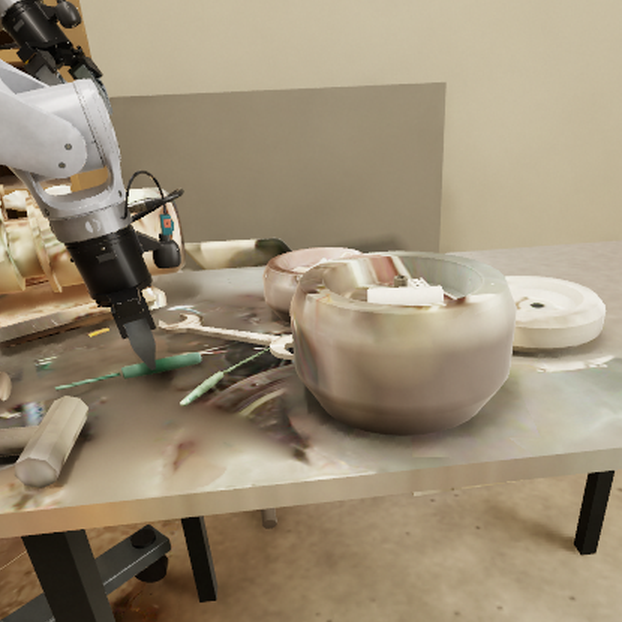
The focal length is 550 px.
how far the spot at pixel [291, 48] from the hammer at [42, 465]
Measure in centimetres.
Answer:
Around 189.6cm, point to point.
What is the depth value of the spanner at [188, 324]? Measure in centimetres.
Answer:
Looks like 78.9cm.
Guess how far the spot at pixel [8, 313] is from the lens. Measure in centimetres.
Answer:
Roughly 83.5cm from the viewpoint.
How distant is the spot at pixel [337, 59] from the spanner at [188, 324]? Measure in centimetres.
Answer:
Around 158.6cm, point to point.
